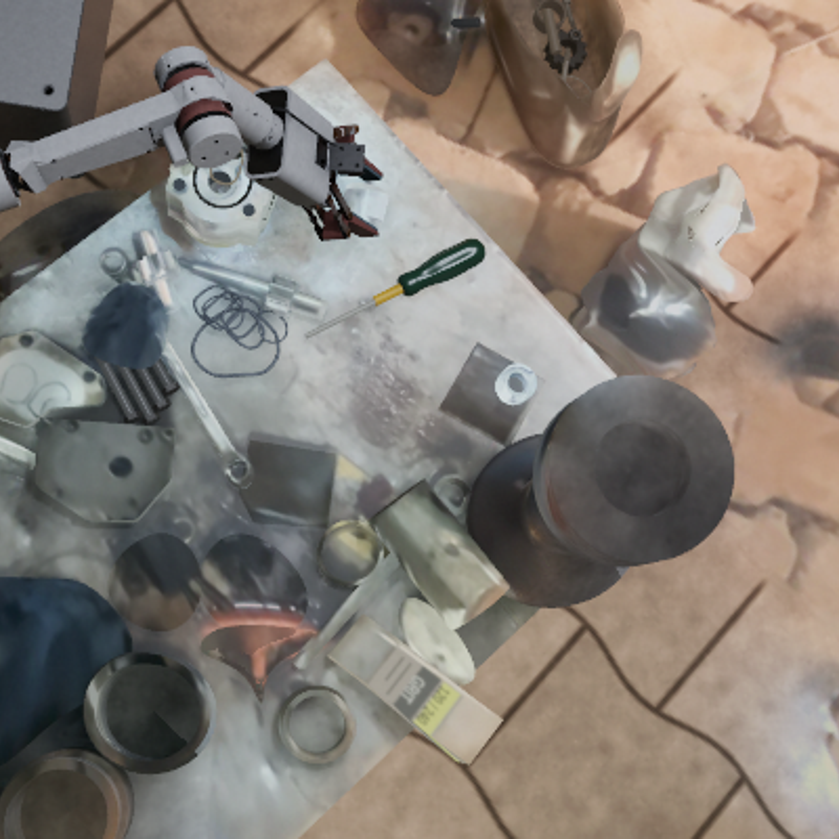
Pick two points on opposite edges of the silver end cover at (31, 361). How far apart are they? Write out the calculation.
Real size ≈ 8.4 cm
Edge pixels: (23, 331), (47, 413)
Size in the image = √((47 − 23)² + (413 − 331)²) = 85 px
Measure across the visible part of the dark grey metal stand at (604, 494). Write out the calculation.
Real size ≈ 13.8 cm
Edge pixels: (557, 413), (645, 563)
Size in the image = √((645 − 557)² + (563 − 413)²) = 174 px
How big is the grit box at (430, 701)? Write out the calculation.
Real size ≈ 17.0 cm
Edge pixels: (344, 635), (484, 743)
Size in the image = √((484 − 344)² + (743 − 635)²) = 177 px
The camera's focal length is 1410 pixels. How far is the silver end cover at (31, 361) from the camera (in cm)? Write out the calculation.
Depth = focal length × real size ÷ size in the image = 1410 × 8.4 ÷ 85 = 139.3 cm
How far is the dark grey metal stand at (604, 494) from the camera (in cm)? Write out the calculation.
Depth = focal length × real size ÷ size in the image = 1410 × 13.8 ÷ 174 = 111.8 cm
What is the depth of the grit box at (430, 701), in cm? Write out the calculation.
Depth = focal length × real size ÷ size in the image = 1410 × 17.0 ÷ 177 = 135.4 cm
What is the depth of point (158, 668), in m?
1.35
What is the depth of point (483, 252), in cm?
146.4
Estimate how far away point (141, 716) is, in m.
1.34
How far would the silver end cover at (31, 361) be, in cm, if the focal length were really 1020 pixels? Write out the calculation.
Depth = focal length × real size ÷ size in the image = 1020 × 8.4 ÷ 85 = 100.8 cm
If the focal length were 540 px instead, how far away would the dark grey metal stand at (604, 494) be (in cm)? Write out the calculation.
Depth = focal length × real size ÷ size in the image = 540 × 13.8 ÷ 174 = 42.8 cm
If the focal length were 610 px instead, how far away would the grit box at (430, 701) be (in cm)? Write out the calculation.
Depth = focal length × real size ÷ size in the image = 610 × 17.0 ÷ 177 = 58.6 cm
